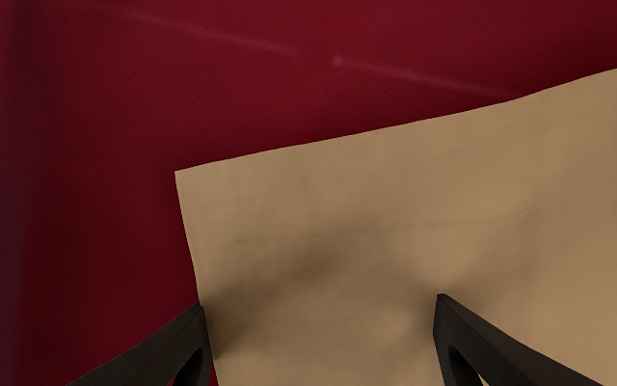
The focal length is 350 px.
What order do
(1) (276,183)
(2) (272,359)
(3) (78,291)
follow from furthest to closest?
(3) (78,291) > (2) (272,359) > (1) (276,183)

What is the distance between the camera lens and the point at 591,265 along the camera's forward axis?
11.1 centimetres

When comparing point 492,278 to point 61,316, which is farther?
point 61,316

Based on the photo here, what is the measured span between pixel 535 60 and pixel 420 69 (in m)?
0.042

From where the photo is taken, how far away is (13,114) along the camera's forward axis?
11.2 centimetres

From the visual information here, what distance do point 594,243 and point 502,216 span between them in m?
0.035

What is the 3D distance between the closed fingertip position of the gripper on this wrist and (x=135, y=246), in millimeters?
72

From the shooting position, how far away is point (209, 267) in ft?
0.322

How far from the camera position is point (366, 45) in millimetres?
117

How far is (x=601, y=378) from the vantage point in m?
0.131

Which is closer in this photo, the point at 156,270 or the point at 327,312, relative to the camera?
the point at 327,312

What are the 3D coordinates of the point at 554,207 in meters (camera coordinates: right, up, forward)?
(0.071, -0.004, 0.101)

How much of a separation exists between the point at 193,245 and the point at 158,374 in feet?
0.103

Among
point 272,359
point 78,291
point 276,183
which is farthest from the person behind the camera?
point 78,291

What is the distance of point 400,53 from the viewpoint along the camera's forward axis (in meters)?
0.119

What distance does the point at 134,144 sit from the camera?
11.8 cm

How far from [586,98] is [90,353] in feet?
0.620

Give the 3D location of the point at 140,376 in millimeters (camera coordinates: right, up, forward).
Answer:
(-33, -36, 70)

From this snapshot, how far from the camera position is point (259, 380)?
0.374 ft

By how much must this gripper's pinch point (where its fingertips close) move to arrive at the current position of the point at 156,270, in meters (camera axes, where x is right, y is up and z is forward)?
(-0.062, 0.008, 0.020)

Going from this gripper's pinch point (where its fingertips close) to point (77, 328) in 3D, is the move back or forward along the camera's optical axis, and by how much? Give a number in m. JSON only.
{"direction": "forward", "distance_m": 0.024}

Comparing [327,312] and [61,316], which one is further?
[61,316]

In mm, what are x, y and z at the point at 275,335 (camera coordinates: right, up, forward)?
(-10, -43, 107)

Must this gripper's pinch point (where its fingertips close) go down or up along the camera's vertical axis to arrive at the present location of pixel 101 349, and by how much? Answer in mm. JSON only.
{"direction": "down", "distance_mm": 25}

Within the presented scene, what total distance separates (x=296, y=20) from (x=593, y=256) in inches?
4.66

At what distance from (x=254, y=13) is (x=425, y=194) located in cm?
7.5

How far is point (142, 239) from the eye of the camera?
129mm
